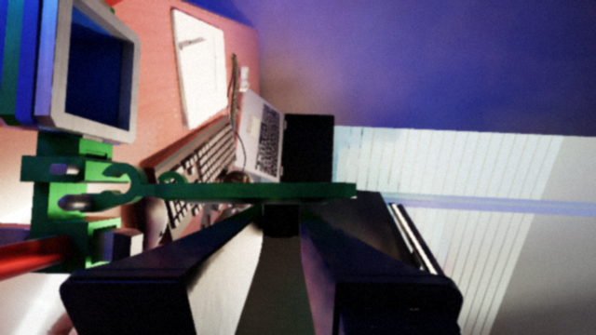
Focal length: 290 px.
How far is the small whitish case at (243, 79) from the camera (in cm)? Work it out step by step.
Physical size: about 8.8 cm
Opposite edges: (243, 66), (243, 92)
Apparent size = 92 - 66 = 26 px
Distance from the camera = focal length * physical size / apparent size = 290 * 8.8 / 26 = 98.2 cm
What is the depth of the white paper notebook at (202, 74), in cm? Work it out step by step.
Physical size: about 21.5 cm
Opposite edges: (196, 18), (207, 119)
Apparent size = sqrt((207 - 196)^2 + (119 - 18)^2) = 102 px
Distance from the camera = focal length * physical size / apparent size = 290 * 21.5 / 102 = 61.1 cm
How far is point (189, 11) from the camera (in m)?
0.603
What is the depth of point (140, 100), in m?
0.444
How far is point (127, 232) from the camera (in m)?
0.145
